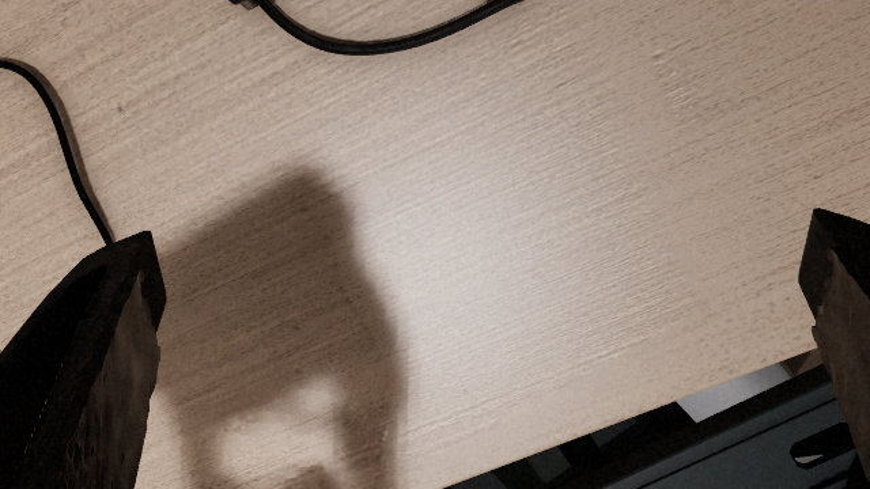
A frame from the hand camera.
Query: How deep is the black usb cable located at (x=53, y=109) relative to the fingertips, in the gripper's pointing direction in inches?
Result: Approximately 9.8 inches.
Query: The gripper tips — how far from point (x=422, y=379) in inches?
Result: Approximately 11.6 inches.
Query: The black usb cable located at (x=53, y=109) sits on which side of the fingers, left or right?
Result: Left.
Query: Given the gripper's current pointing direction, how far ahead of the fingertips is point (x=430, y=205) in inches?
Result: Approximately 8.7 inches.
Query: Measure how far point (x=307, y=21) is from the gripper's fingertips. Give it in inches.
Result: Approximately 10.5 inches.
